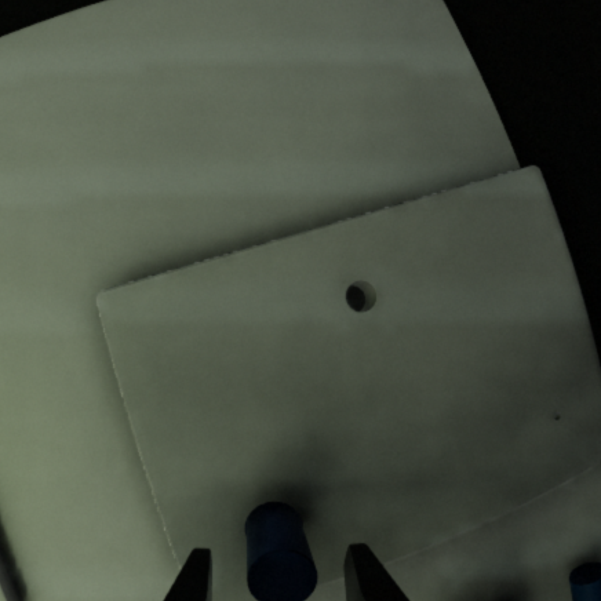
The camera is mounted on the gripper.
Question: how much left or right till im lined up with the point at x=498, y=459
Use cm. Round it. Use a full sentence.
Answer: Taken left-right from the claw, the point at x=498, y=459 is located 7 centimetres right.

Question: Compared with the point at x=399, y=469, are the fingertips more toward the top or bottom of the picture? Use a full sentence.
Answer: The fingertips are closer to the bottom edge than the point at x=399, y=469.

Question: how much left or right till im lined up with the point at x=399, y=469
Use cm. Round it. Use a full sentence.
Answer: Taken left-right from the claw, the point at x=399, y=469 is located 4 centimetres right.

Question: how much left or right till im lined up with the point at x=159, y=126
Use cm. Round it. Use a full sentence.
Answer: Taken left-right from the claw, the point at x=159, y=126 is located 4 centimetres left.

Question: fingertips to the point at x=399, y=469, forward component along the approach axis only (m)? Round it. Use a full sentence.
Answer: Along where the gripper points, the separation between its tips and the point at x=399, y=469 is 0.03 metres.

